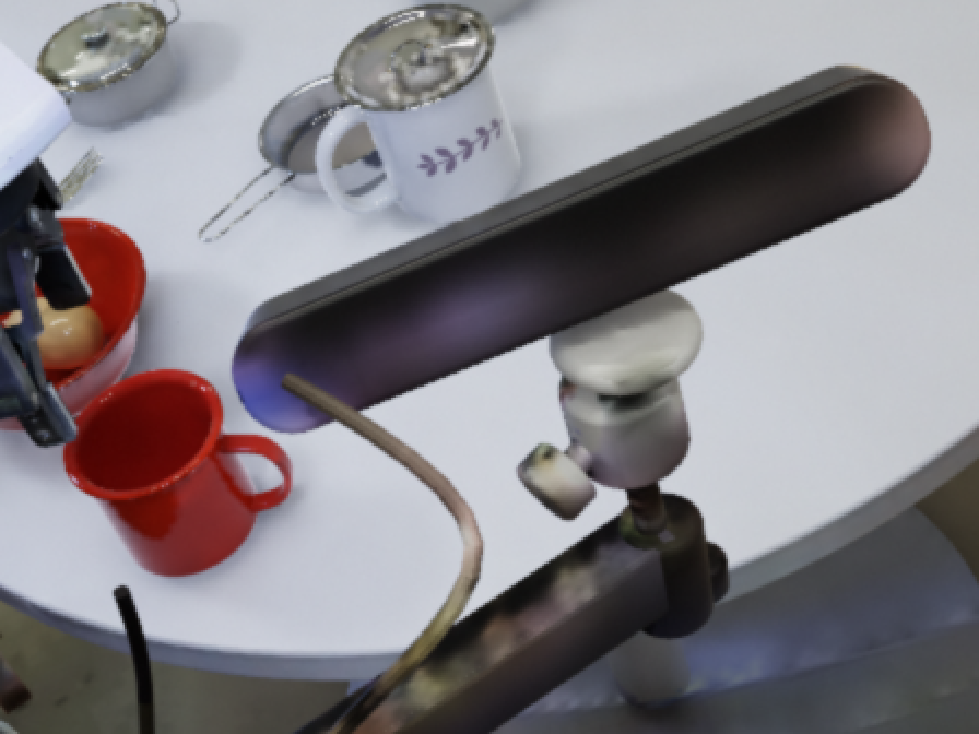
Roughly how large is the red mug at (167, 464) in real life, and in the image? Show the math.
Physical size ~ 11.4 cm
Edge pixels: (98, 395), (244, 541)
Size in the image = sqrt((244 - 98)**2 + (541 - 395)**2) = 206 px
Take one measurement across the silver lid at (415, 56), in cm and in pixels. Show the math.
Physical size ~ 9.9 cm
Edge pixels: (334, 84), (493, 31)
Size in the image = sqrt((493 - 334)**2 + (84 - 31)**2) = 168 px
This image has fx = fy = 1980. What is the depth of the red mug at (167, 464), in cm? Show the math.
Depth = focal length * physical size / size in the image = 1980 * 11.4 / 206 = 109.6 cm
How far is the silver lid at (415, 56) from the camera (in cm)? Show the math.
Depth = focal length * physical size / size in the image = 1980 * 9.9 / 168 = 116.7 cm
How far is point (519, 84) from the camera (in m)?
1.291
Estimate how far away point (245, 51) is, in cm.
141.3
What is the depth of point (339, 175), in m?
1.257
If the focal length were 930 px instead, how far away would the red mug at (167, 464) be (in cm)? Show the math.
Depth = focal length * physical size / size in the image = 930 * 11.4 / 206 = 51.5 cm
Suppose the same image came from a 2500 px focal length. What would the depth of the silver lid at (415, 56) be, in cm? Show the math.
Depth = focal length * physical size / size in the image = 2500 * 9.9 / 168 = 147.3 cm
